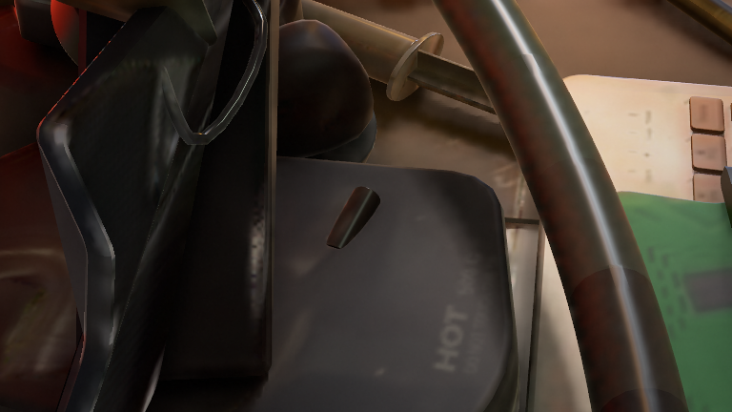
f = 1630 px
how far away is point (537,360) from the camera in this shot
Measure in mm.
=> From where the picture was taken, point (537,360) is about 363 millimeters away.
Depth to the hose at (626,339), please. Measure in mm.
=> The depth of the hose at (626,339) is 310 millimeters.
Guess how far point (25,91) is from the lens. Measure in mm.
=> The depth of point (25,91) is 414 millimeters.
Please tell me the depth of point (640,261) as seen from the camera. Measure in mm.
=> In this image, the depth of point (640,261) is roughly 335 millimeters.
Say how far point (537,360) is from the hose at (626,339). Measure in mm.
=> The vector from point (537,360) to the hose at (626,339) has a length of 55 millimeters.
